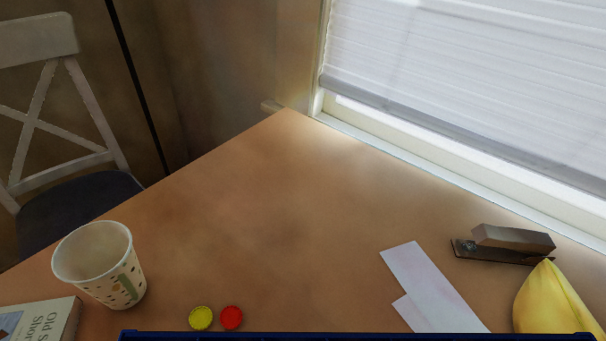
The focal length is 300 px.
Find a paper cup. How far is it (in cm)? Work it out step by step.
Location: (105, 245)
Opposite edges: (65, 237), (146, 283)
Size in pixels = sqrt((146 - 65)^2 + (283 - 237)^2) = 93 px
Actual size ≈ 12.1 cm
Depth = focal length * actual size / size in pixels = 300 * 12.1 / 93 = 39.0 cm
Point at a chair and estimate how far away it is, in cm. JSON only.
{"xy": [59, 220], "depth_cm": 83.8}
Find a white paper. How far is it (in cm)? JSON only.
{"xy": [416, 272], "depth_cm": 45.9}
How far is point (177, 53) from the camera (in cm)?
108.2
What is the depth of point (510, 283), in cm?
45.1
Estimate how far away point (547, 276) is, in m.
0.40
